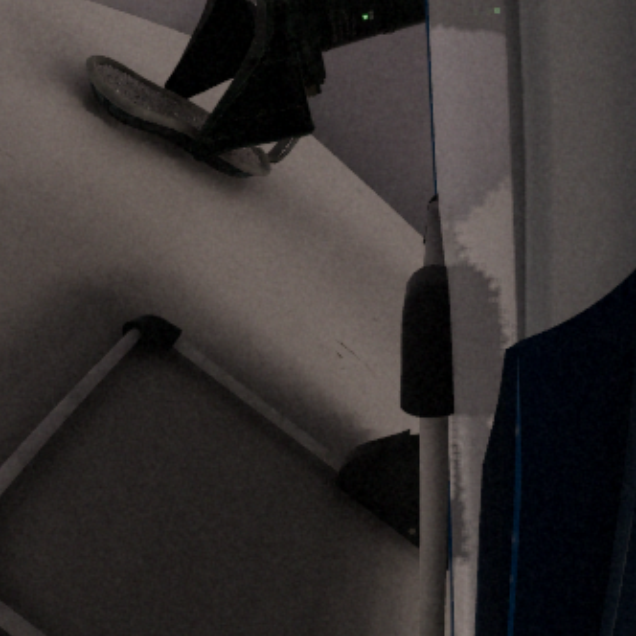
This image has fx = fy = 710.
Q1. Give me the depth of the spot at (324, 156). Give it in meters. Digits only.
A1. 0.834

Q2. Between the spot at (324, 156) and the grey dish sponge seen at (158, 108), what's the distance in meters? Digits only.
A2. 0.399

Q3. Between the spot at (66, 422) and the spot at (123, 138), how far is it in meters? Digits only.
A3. 0.266

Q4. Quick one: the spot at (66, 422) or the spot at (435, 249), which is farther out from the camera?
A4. spot at (66, 422)

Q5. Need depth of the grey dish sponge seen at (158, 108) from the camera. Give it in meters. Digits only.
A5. 0.454

